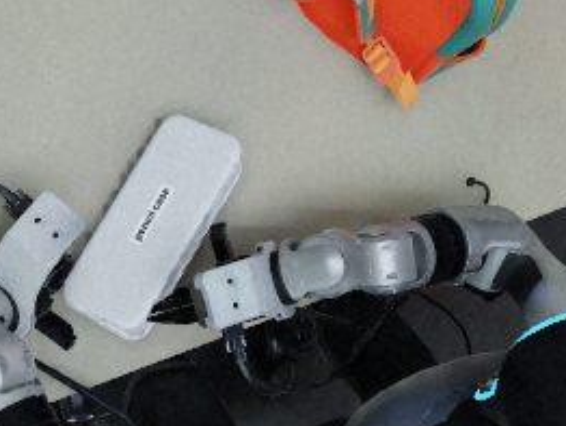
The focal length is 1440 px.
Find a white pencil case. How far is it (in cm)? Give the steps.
Location: (150, 221)
Edges: (97, 322), (213, 127)
Size in the image = √((213 − 97)² + (322 − 127)²) = 227 px
Physical size ≈ 20.5 cm
Distance from the camera = focal length × physical size / size in the image = 1440 × 20.5 / 227 = 130.0 cm
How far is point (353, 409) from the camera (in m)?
2.19
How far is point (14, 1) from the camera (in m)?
1.37
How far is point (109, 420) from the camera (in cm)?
200.8
